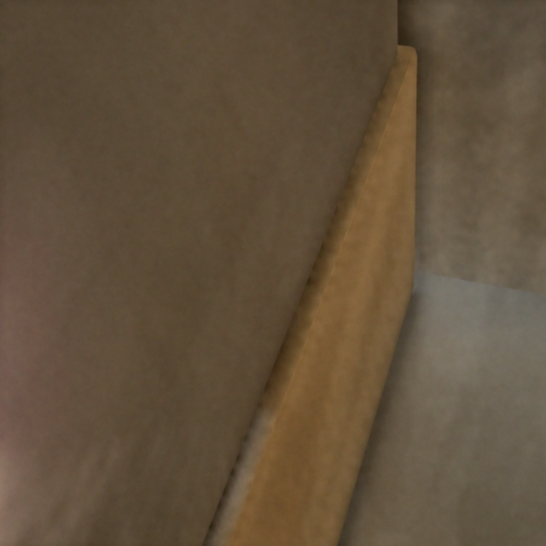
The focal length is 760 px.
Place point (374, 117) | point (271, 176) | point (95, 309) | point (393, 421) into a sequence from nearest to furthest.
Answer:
point (95, 309) < point (271, 176) < point (374, 117) < point (393, 421)

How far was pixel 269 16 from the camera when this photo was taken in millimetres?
153

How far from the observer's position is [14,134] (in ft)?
0.28

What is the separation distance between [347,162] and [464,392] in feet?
0.53

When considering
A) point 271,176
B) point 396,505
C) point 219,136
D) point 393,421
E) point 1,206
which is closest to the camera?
point 1,206

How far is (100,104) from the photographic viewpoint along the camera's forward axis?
10.2 cm

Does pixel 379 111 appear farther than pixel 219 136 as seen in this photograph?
Yes

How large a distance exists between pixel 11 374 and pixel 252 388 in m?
0.10

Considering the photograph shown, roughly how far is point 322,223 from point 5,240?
13.8cm

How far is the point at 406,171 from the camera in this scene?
304 millimetres

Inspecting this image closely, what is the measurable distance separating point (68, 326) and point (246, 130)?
64 millimetres

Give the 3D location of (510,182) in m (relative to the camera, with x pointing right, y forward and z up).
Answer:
(0.102, 0.327, 0.039)

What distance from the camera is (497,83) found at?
29.0 cm

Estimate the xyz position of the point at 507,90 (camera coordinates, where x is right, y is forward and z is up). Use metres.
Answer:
(0.090, 0.291, 0.070)

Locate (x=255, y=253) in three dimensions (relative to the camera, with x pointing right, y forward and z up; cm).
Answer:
(-0.4, 17.0, 0.4)

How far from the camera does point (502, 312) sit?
1.227 feet

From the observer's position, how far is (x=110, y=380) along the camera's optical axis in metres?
0.12

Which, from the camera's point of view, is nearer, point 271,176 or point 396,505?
point 271,176

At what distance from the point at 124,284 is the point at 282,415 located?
0.295ft

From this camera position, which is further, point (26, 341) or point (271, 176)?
point (271, 176)

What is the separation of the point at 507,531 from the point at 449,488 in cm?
2.8

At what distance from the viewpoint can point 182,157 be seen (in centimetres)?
12.8

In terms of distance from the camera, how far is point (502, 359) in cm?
35.8
